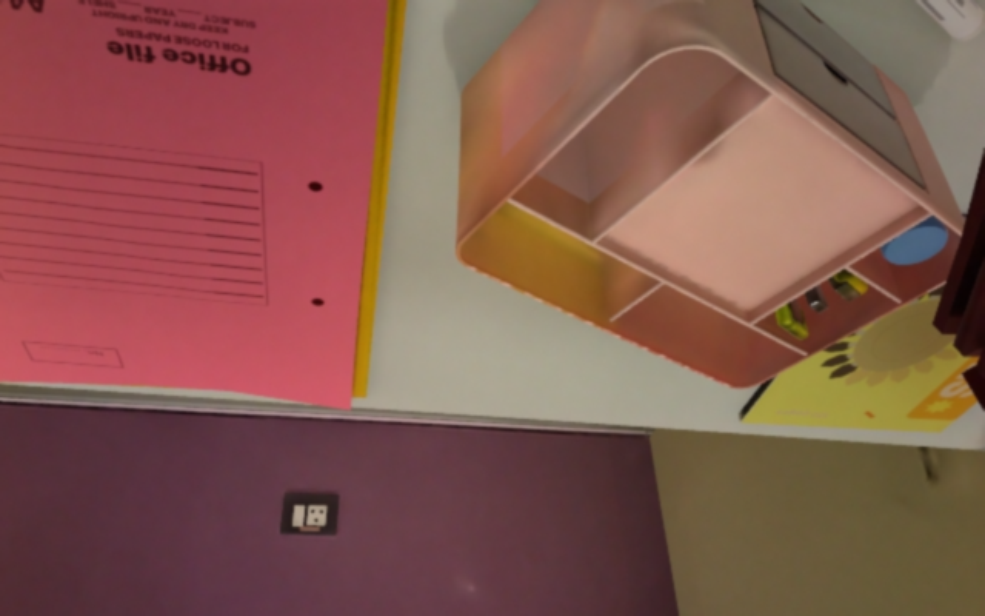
Query: Test item: indicate whether the surface at (299, 230) is located left or right of the gripper.
Result: left
Query: Give the horizontal offset in the image from the fingertips to the surface at (762, 265). Report lengths in mm.
Result: right by 131
Query: Does the end effector have to travel left to line up with the surface at (808, 31)?
Result: No
Query: Approach-axis distance from fingertips to the surface at (808, 31), please. Report lengths in mm.
Result: 273
